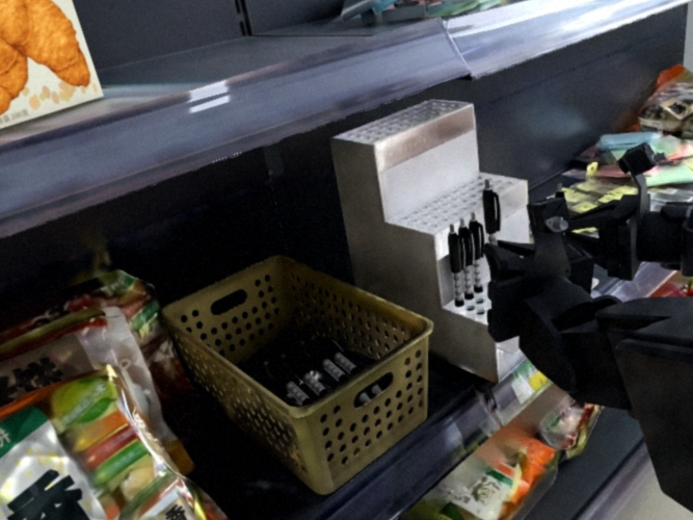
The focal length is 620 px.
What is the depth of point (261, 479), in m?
0.611
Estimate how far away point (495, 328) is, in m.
0.563
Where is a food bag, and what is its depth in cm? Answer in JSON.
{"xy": [36, 328], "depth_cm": 58.1}
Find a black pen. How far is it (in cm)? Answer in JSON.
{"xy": [489, 195], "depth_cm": 61.3}
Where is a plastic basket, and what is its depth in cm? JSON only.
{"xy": [209, 370], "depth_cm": 66.2}
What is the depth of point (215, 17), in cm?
70.5
